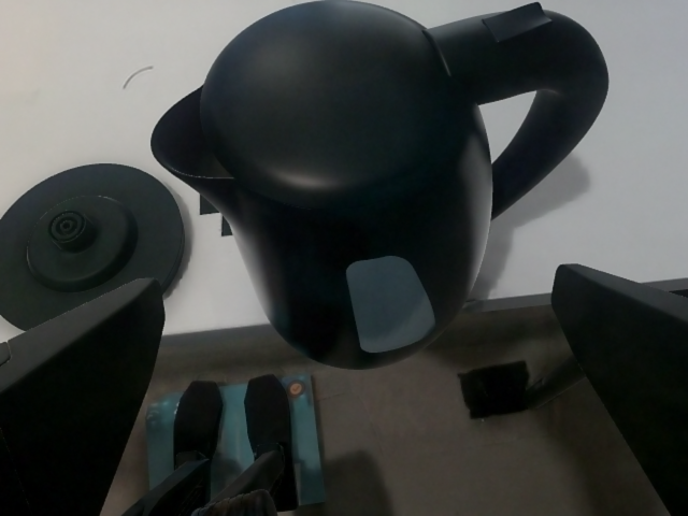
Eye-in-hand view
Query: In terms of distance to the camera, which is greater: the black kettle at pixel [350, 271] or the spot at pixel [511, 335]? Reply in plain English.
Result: The spot at pixel [511, 335] is further.
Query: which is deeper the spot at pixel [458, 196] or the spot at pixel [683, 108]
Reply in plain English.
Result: The spot at pixel [683, 108] is more distant.
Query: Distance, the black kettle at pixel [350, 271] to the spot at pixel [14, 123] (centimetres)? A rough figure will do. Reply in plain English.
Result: They're about 41 cm apart.
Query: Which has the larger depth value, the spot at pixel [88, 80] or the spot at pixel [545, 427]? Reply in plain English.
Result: The spot at pixel [545, 427], I'd say.
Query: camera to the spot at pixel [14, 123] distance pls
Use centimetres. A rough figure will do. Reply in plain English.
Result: It's 48 cm away.
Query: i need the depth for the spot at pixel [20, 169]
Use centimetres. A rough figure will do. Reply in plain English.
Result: It's roughly 45 cm from the lens.
